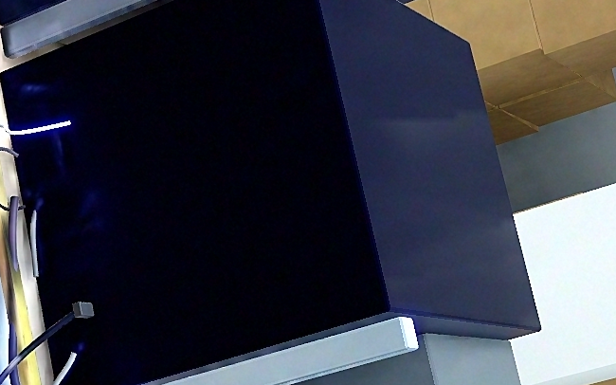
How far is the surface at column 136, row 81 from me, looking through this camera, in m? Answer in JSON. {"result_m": 1.36}
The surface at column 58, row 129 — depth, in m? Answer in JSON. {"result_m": 1.39}
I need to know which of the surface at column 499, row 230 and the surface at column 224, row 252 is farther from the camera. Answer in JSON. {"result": "surface at column 499, row 230"}
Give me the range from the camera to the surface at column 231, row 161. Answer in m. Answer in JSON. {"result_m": 1.30}
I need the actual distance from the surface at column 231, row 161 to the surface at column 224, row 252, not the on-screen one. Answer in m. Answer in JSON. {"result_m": 0.08}
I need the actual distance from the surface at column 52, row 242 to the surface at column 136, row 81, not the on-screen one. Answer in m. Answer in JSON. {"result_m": 0.16}
